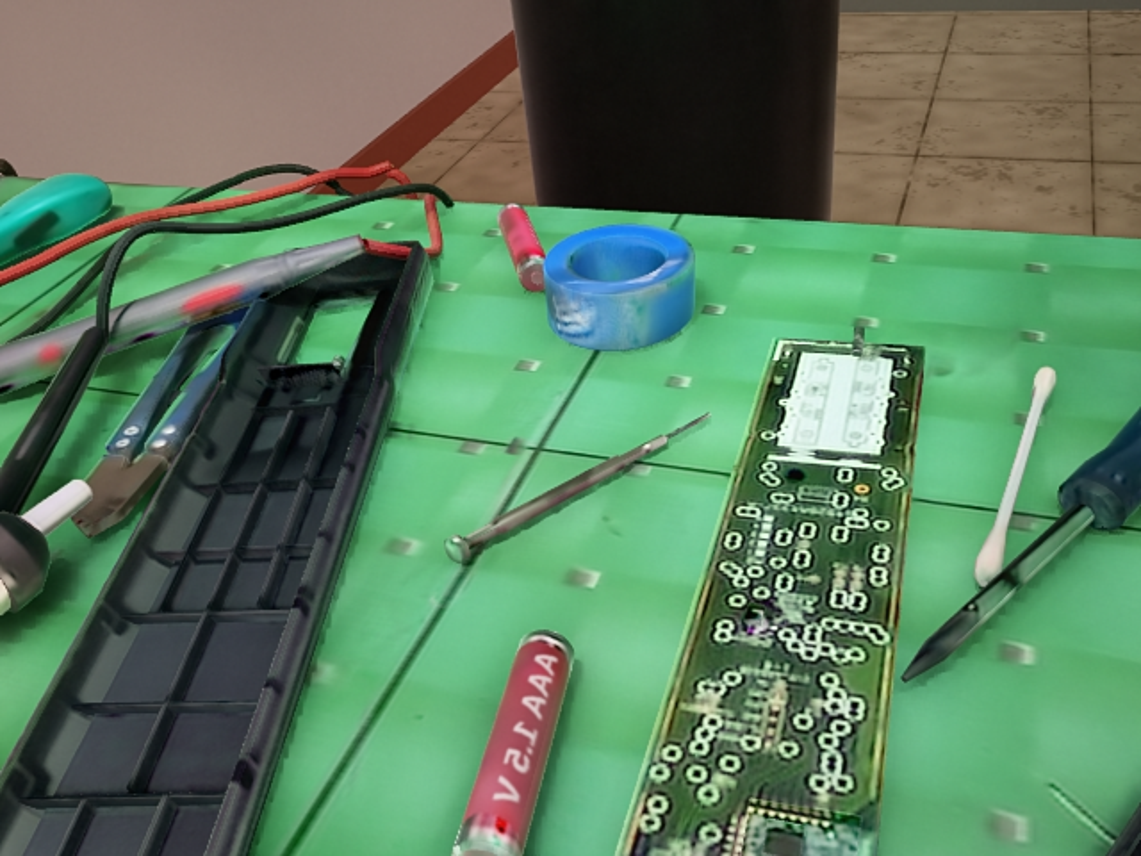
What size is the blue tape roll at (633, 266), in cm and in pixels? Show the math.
True span ≈ 3.9 cm
Opposite edges: (545, 287), (694, 287)
Span in pixels = 694 - 545 = 149 px
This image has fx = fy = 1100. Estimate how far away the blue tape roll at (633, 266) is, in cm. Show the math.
Distance from the camera = focal length × true span / span in pixels = 1100 × 3.9 / 149 = 28.8 cm
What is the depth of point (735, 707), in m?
0.18
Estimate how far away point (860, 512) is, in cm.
22.0
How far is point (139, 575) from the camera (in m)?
0.22
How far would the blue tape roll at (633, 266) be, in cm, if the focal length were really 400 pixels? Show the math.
Distance from the camera = focal length × true span / span in pixels = 400 × 3.9 / 149 = 10.5 cm
